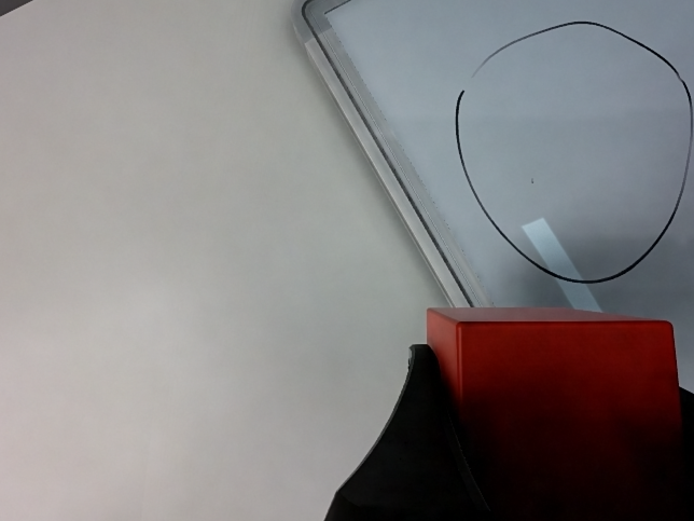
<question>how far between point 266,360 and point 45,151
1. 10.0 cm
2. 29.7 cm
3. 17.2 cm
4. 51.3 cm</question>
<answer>3</answer>
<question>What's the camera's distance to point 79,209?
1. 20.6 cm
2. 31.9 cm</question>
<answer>1</answer>
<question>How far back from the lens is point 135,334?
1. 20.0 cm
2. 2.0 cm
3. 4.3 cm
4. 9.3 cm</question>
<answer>1</answer>
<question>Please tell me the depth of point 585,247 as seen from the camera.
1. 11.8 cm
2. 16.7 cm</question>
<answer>2</answer>
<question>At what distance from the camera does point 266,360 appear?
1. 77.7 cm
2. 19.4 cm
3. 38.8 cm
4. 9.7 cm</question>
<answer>2</answer>
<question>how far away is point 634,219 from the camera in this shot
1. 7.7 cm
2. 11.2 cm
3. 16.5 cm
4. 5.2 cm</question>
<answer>3</answer>
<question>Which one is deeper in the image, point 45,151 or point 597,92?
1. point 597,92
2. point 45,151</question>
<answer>2</answer>
